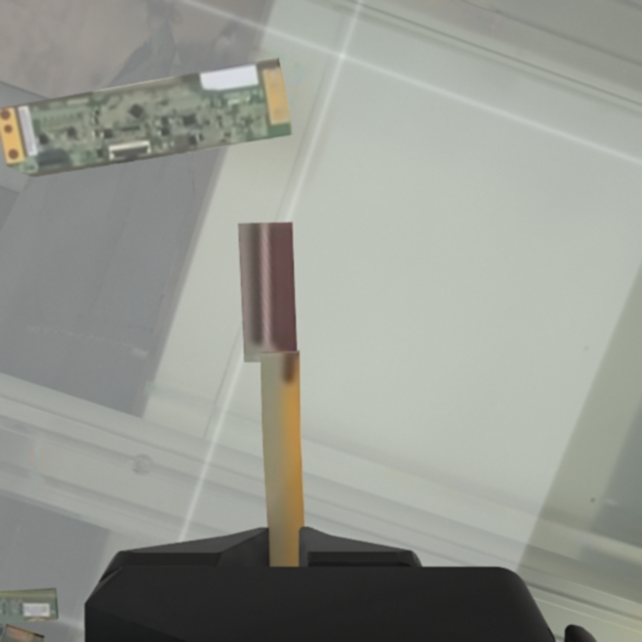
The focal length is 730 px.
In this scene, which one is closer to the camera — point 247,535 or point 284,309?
point 247,535

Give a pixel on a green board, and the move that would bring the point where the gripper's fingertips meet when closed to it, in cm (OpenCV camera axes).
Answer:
(49, 123), offset (-13.9, -17.0, 20.1)

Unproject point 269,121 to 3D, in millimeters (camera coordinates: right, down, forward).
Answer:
(-28, -109, 399)

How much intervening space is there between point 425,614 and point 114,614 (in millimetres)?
47

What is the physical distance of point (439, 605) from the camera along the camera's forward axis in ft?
0.36

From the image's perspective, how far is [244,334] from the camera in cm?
19.0

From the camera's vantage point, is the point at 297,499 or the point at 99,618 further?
the point at 297,499

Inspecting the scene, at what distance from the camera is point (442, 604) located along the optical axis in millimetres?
111

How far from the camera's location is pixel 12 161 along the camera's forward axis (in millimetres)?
403

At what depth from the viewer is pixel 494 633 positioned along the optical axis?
102 millimetres

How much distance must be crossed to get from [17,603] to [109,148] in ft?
0.91

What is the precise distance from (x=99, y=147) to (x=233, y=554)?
31.7 cm

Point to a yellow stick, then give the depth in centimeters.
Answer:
(275,348), 19.0 centimeters

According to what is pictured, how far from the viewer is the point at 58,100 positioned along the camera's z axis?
15.68 inches

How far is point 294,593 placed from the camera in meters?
0.12

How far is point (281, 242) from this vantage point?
0.19m

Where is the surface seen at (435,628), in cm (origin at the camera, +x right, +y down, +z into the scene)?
(1.6, 4.4, 10.5)

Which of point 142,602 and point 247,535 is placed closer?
point 142,602
